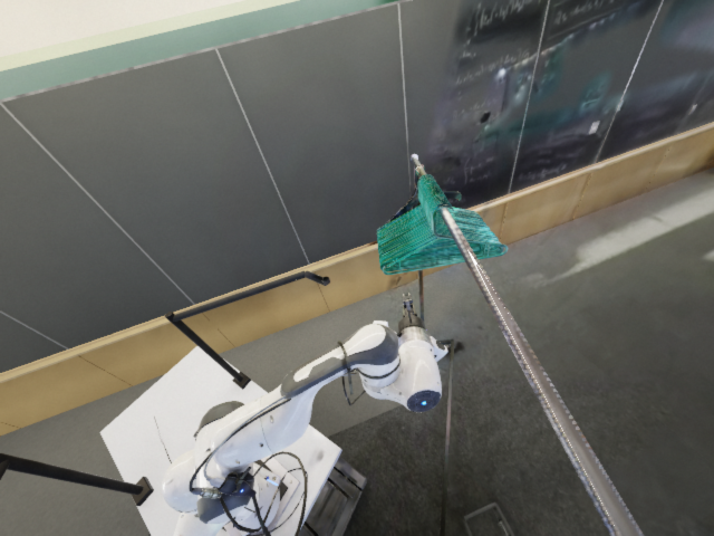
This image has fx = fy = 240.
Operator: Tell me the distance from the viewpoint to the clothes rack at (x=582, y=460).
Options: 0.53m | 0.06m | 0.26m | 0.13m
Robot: 0.26m
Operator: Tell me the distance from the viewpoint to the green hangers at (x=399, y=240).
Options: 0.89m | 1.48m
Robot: 0.89m
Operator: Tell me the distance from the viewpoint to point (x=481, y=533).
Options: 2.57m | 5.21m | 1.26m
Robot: 1.26m
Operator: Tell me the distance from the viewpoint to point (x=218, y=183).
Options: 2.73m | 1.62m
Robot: 1.62m
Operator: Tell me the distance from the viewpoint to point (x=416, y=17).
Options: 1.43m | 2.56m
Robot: 1.43m
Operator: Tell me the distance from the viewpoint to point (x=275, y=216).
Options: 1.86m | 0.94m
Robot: 1.86m
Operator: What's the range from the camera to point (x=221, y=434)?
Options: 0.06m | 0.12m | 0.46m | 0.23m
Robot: 0.46m
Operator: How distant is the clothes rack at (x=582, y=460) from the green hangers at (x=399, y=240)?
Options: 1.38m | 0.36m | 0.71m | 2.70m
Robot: 0.71m
